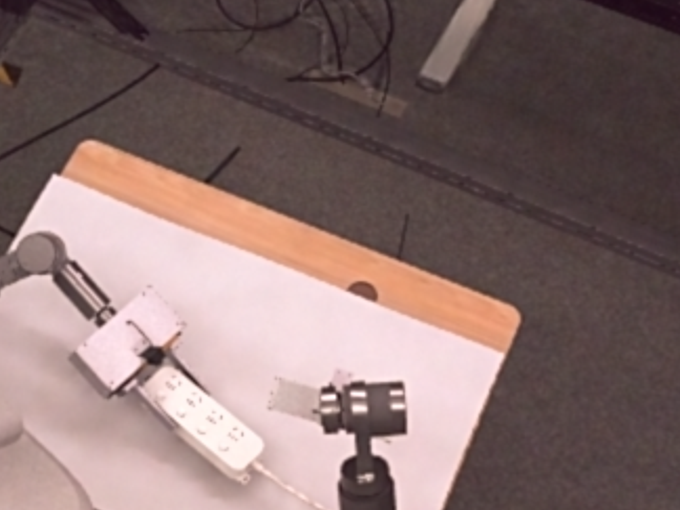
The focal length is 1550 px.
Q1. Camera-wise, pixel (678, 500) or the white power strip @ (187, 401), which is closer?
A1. the white power strip @ (187, 401)

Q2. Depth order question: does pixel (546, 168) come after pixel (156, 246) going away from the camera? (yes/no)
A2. yes

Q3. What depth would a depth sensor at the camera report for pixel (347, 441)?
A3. 2.38 m

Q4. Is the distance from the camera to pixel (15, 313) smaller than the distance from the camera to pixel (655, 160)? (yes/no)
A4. yes

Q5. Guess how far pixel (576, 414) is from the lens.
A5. 3.16 m

